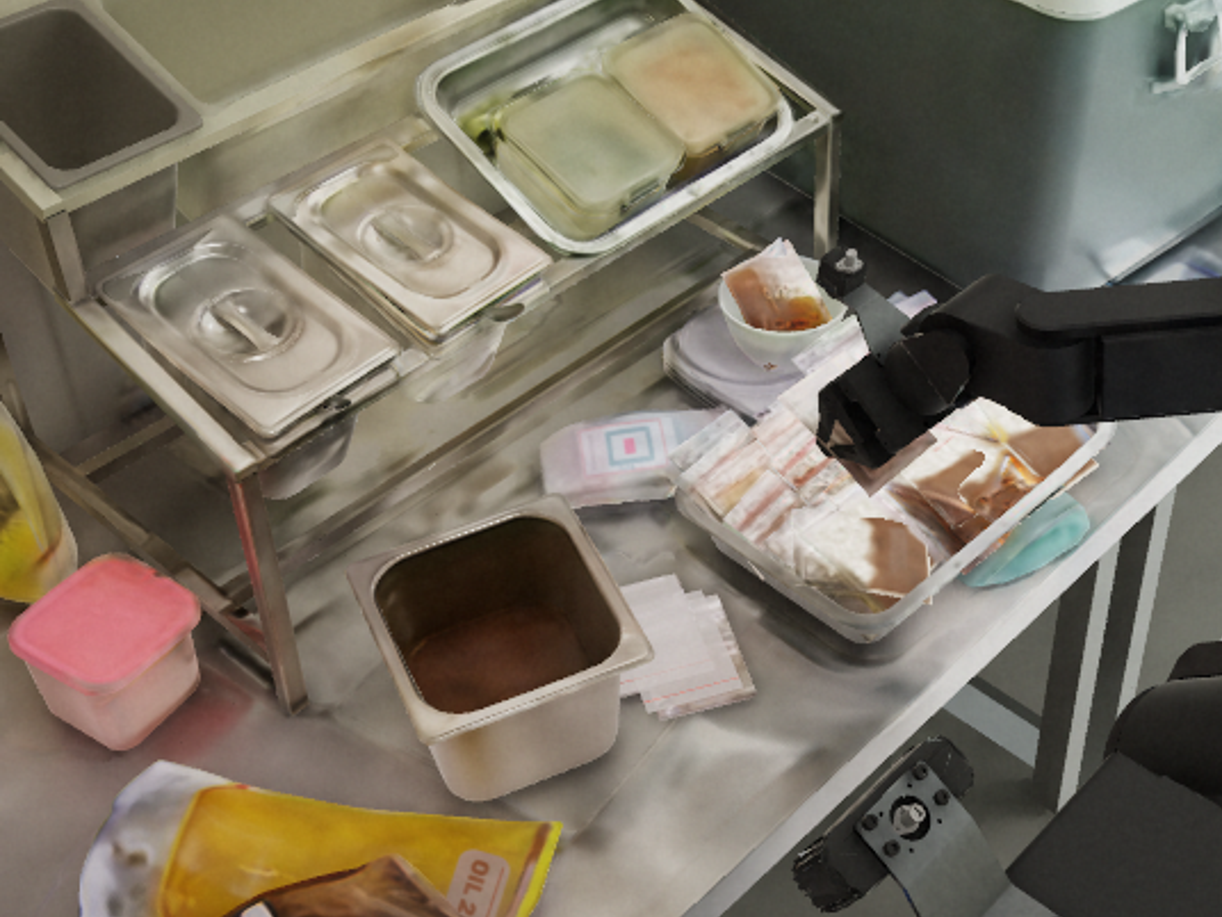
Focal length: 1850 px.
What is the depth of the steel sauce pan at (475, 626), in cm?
127.3
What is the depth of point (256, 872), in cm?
113.1
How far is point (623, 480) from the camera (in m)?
1.45
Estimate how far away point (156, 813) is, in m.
1.13
